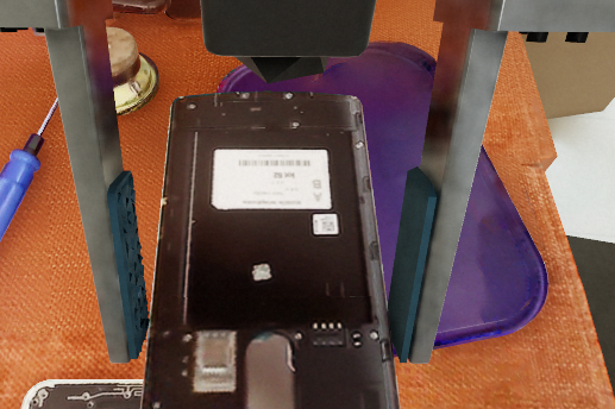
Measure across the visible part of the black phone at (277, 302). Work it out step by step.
True size ≈ 7.6 cm
Edges: (151, 302), (387, 302)
Size in the image = 387 - 151 = 236 px
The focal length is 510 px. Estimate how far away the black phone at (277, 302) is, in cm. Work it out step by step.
Depth = focal length · true size / size in the image = 510 · 7.6 / 236 = 16.4 cm
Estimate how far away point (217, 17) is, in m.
0.068
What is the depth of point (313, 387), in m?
0.150
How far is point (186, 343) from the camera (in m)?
0.156
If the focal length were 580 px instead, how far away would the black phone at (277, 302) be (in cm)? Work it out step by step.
Depth = focal length · true size / size in the image = 580 · 7.6 / 236 = 18.7 cm
